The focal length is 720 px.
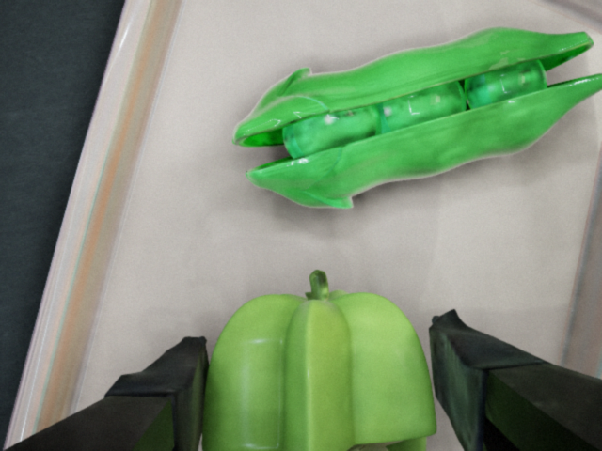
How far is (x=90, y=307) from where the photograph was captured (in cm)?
18.5

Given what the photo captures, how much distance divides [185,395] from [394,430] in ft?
0.15

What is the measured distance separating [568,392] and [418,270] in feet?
0.29

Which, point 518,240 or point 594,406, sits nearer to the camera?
point 594,406

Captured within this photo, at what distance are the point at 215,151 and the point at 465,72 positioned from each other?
2.67 inches

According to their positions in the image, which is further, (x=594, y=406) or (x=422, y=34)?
(x=422, y=34)

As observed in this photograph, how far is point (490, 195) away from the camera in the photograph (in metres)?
0.20

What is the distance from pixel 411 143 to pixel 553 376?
0.237 feet

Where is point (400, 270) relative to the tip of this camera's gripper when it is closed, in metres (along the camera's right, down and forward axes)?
(0.024, -0.014, 0.040)

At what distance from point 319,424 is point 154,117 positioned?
0.10 meters

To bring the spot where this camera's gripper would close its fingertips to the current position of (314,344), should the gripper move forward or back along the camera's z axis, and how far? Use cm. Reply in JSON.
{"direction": "back", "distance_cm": 2.0}

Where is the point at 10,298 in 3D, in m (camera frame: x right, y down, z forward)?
(-0.076, 0.019, 0.187)

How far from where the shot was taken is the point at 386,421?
0.471 feet

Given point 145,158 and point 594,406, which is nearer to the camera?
point 594,406

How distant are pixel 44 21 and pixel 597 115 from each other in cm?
15.5

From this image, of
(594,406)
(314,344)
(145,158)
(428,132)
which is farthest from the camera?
(145,158)

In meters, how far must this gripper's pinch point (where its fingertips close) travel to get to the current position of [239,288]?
0.04

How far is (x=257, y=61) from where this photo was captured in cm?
19.4

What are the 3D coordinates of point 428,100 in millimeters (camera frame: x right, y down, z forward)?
(31, -30, 172)

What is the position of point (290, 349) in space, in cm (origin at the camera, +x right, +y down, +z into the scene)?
(-0.2, 2.4, 14.0)

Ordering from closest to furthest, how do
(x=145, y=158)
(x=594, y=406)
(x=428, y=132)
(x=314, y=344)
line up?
(x=594, y=406) < (x=314, y=344) < (x=428, y=132) < (x=145, y=158)

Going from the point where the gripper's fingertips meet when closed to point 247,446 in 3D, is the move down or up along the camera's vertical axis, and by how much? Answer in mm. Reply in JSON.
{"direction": "down", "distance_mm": 18}

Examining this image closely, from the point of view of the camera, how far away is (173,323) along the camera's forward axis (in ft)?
0.62

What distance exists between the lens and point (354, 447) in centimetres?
14.7

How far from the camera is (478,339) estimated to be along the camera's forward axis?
139 millimetres

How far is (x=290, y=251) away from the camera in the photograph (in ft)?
0.63

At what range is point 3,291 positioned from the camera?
18.7 cm
